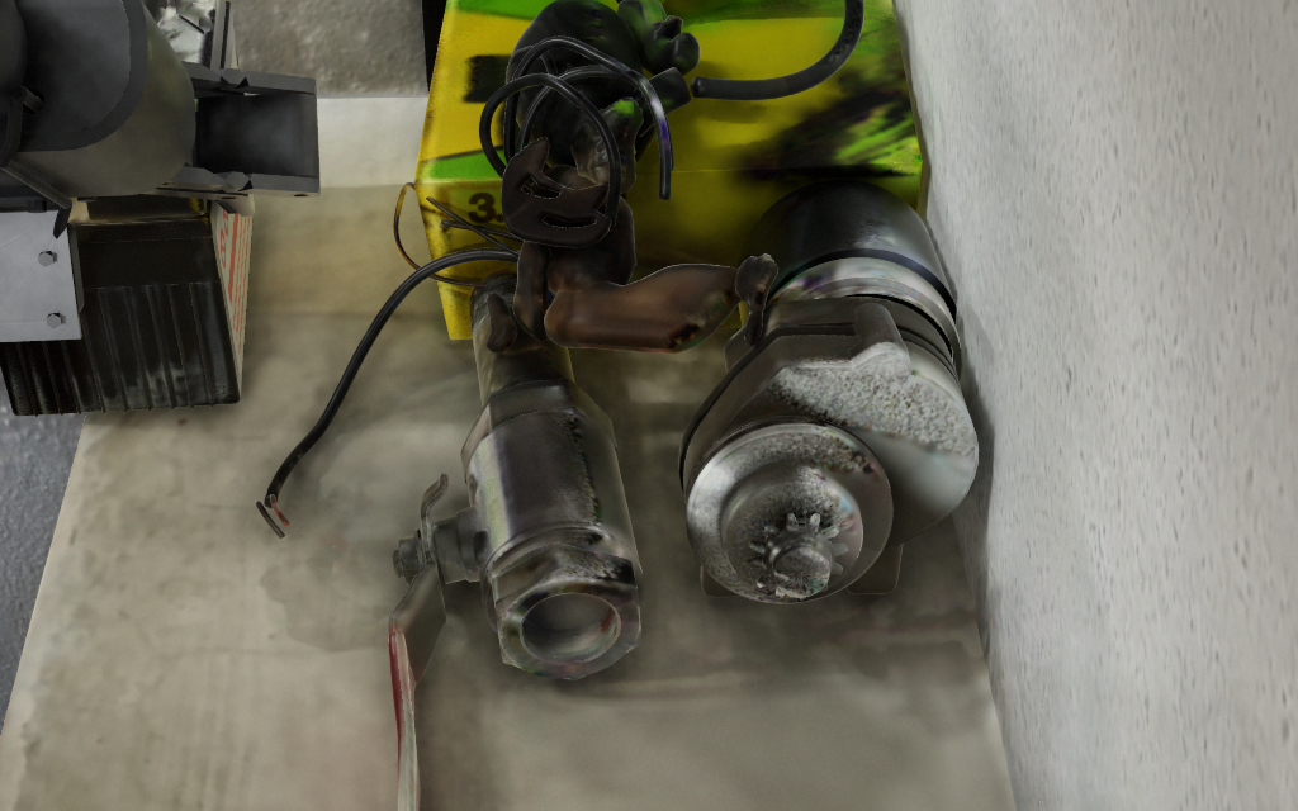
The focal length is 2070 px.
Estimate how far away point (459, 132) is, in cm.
65.1
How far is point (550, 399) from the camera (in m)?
0.595
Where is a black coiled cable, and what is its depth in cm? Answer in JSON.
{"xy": [557, 79], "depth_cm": 58.9}
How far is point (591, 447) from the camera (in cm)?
58.4
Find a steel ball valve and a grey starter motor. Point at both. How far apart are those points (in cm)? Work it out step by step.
Steel ball valve: pixel (568, 581), depth ≈ 54.4 cm
Grey starter motor: pixel (841, 436), depth ≈ 54.6 cm
Difference in the image plane ≈ 8.1 cm
Depth difference = 54.6 - 54.4 = 0.2 cm
Total distance = √(difference in the image plane² + depth difference²) = √(8.1² + 0.2²) = 8.1 cm
